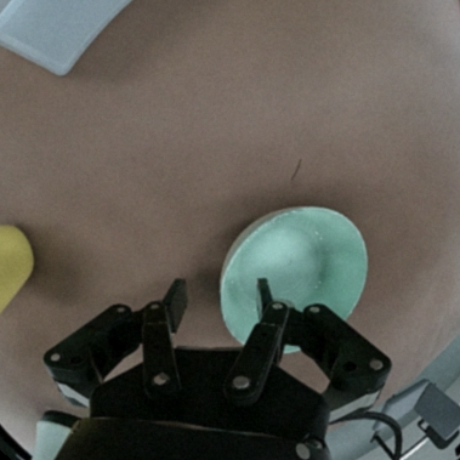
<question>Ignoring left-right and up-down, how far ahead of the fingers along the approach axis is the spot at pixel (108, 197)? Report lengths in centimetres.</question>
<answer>1.1 centimetres forward.</answer>
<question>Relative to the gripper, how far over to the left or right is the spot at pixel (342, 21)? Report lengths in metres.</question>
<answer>I'd say 0.126 metres to the right.</answer>
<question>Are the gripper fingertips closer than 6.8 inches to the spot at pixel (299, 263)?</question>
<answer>Yes</answer>
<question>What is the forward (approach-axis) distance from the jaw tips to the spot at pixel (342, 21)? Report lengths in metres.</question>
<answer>Estimated 0.052 metres.</answer>
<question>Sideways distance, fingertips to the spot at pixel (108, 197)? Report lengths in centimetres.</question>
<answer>Maybe 9.0 centimetres to the left.</answer>
